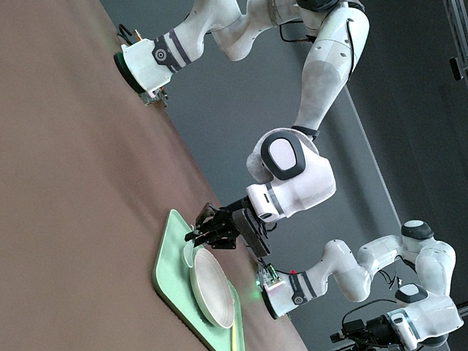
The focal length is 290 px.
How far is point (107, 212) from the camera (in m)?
0.505
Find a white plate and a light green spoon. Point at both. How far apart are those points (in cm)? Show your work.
White plate: pixel (214, 305), depth ≈ 70.1 cm
Light green spoon: pixel (186, 251), depth ≈ 64.2 cm
Gap in the image plane ≈ 15.9 cm
Depth gap = 70.1 - 64.2 = 5.9 cm
Distance = √(gap in the image plane² + depth gap²) = √(15.9² + 5.9²) = 17.0 cm
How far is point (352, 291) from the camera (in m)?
1.128
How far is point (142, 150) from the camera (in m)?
0.774
